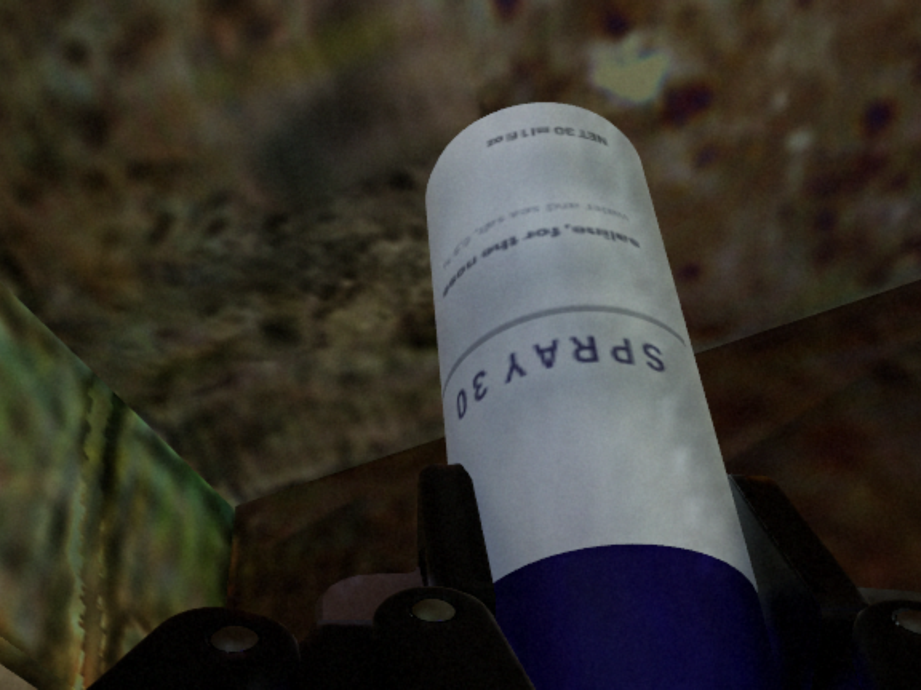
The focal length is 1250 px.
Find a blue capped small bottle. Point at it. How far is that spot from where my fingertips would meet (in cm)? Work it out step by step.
Where the fingertips would meet: pixel (588, 533), depth: about 16.8 cm
Blue capped small bottle: pixel (557, 336), depth: about 16.1 cm
Forward = object depth - fingertip depth = 16.1 - 16.8 = -0.7 cm
Right of the fingertips: about -0.5 cm
Down from the fingertips: about -2.6 cm
Distance = sqrt(forward^2 + right^2 + down^2) = sqrt((-0.7)^2 + (-0.5)^2 + (-2.6)^2) = 2.7 cm
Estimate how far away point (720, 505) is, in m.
0.15
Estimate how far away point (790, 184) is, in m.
0.26
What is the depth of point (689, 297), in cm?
28.2
